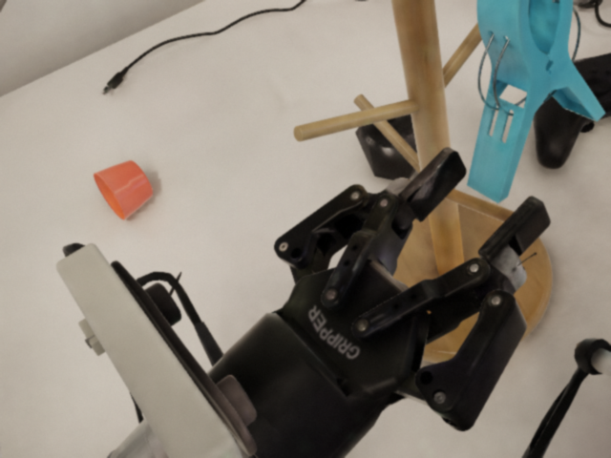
Input: Can you tell me whether the wooden holder located at (421, 49) or the blue peg located at (540, 27) is closer to the camera?
Options: the blue peg | the wooden holder
Output: the blue peg
Input: Estimate the distance between the camera and the spot at pixel (312, 204).
Options: 93.6 centimeters | 66.5 centimeters
Output: 66.5 centimeters
Input: Pick the nearer of the spot at pixel (150, 145) and the spot at pixel (96, 397).
Options: the spot at pixel (96, 397) | the spot at pixel (150, 145)
Output: the spot at pixel (96, 397)
Input: The red cup located at (126, 194) or the spot at pixel (382, 433), which one's closer?
Options: the spot at pixel (382, 433) | the red cup located at (126, 194)
Output: the spot at pixel (382, 433)
Input: Between the spot at pixel (7, 131) and the red cup located at (126, 194), what's the distance?
Options: 59.7 centimeters | 29.3 centimeters
Output: 29.3 centimeters
Input: I need the actual distance from the blue peg located at (540, 27) to the wooden holder located at (421, 49), not the on-screen one.
Options: 7.8 centimeters | 16.7 centimeters
Output: 7.8 centimeters
Input: What's the camera's distance to the spot at pixel (109, 243)?
Options: 103.4 centimeters | 70.5 centimeters
Output: 70.5 centimeters
